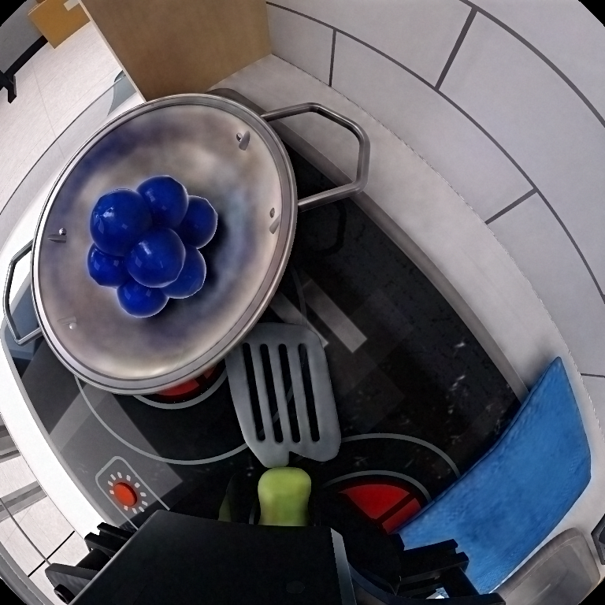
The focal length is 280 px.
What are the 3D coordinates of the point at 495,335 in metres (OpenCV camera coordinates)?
(0.079, 0.014, 0.097)

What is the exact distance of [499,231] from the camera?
0.10 meters

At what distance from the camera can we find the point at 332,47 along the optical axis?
86 mm

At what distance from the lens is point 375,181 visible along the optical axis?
0.342ft

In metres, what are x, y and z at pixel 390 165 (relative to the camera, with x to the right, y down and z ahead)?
(0.037, -0.058, 0.105)

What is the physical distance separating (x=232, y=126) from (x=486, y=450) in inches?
6.11

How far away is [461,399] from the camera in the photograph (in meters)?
0.09

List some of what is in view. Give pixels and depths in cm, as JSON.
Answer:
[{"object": "blue toy grapes", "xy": [149, 237], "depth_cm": 6.6}]

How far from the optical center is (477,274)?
10.0 cm

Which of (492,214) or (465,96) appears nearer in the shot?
(465,96)

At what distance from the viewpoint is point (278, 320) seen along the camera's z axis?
0.311ft

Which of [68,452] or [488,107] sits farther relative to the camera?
[68,452]

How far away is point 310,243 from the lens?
0.10m

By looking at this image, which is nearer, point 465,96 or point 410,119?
point 465,96

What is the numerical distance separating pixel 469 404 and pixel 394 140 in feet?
0.38

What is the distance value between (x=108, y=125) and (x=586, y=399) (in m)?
0.26

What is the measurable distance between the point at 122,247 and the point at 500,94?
11.7 centimetres

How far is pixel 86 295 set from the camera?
0.09 metres
